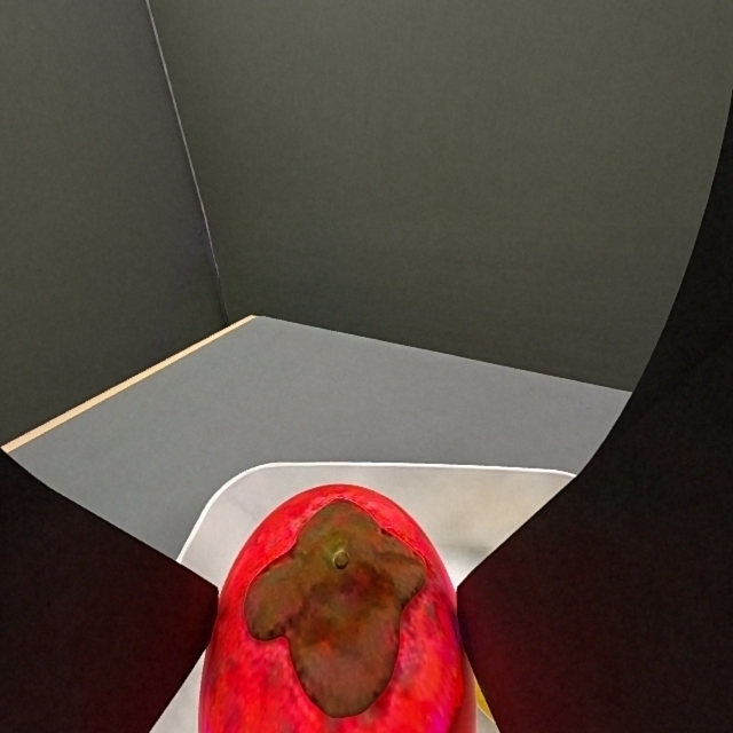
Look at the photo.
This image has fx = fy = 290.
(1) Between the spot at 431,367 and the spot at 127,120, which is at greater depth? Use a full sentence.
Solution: Between the spot at 431,367 and the spot at 127,120, the object deeper in the scene is the spot at 127,120.
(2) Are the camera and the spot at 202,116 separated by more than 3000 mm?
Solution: No
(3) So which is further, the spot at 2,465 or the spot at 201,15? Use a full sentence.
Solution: Between the spot at 2,465 and the spot at 201,15, the more distant from the lens is the spot at 201,15.
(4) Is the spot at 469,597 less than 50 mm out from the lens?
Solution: No
